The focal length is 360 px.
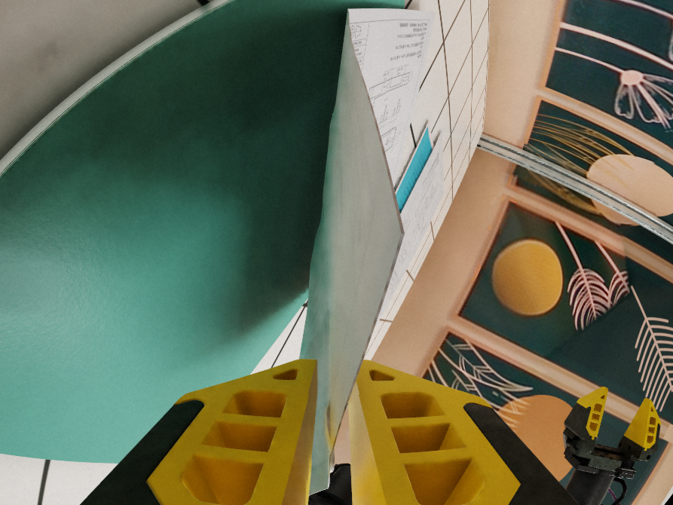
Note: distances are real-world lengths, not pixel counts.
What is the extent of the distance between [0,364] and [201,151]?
100 mm

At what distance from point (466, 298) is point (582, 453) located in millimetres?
510

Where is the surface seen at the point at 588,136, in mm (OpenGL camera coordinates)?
(519, 233, -588)

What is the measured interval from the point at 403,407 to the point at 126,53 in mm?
125

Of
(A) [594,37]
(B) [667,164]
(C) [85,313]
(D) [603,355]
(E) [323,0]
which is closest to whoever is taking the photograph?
(C) [85,313]

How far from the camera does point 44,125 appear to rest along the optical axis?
0.067 meters

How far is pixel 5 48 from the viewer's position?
2.17 inches

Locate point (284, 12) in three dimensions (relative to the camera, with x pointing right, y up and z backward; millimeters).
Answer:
(-19, 90, -113)

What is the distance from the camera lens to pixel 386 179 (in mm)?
30

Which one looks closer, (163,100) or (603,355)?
(163,100)

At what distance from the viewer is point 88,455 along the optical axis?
0.127 metres

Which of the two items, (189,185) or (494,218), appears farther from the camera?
(494,218)

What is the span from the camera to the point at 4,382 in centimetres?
7.5

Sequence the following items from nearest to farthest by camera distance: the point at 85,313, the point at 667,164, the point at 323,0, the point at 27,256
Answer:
1. the point at 27,256
2. the point at 85,313
3. the point at 323,0
4. the point at 667,164

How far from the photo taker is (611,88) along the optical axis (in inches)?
17.22

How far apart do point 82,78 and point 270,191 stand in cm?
10.3

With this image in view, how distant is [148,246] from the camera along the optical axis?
0.116 meters

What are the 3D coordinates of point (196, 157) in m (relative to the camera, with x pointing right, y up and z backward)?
(-0.049, 0.033, -0.116)

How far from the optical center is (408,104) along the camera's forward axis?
27.2cm

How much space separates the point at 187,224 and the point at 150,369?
0.075m

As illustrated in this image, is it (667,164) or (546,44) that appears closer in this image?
(546,44)

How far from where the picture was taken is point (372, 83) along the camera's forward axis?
19.1cm

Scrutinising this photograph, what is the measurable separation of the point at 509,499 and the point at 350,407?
2.24 inches
